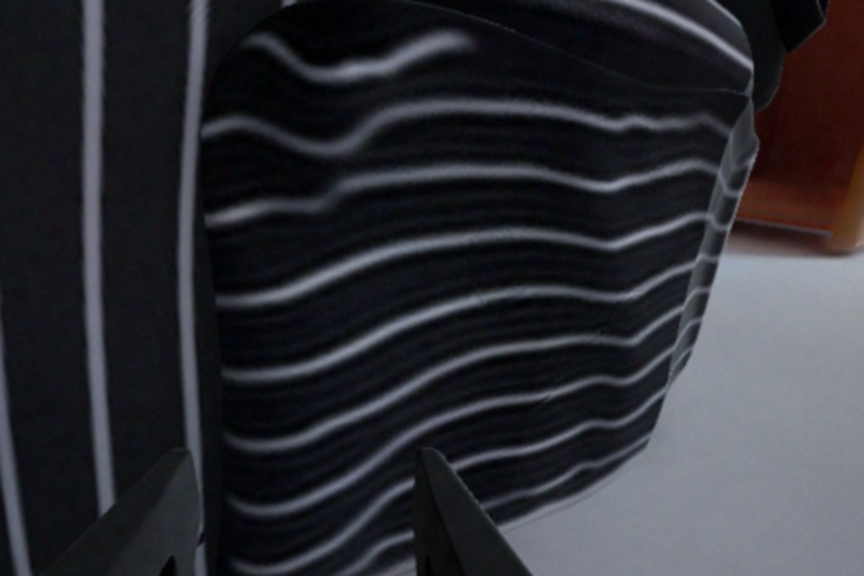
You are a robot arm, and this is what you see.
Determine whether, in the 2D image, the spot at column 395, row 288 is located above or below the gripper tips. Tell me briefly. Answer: In the 2D image, the spot at column 395, row 288 is above the gripper tips.
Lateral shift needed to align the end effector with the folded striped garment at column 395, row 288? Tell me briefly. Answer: 0.02 metres right or so.
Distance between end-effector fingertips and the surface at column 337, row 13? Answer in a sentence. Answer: The gap is 0.08 metres.
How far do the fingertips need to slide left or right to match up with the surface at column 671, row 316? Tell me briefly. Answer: Maybe 0.12 metres right.
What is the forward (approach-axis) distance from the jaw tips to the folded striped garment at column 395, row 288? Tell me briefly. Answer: Roughly 0.05 metres ahead of the tips.
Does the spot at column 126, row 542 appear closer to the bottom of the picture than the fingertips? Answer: Yes.
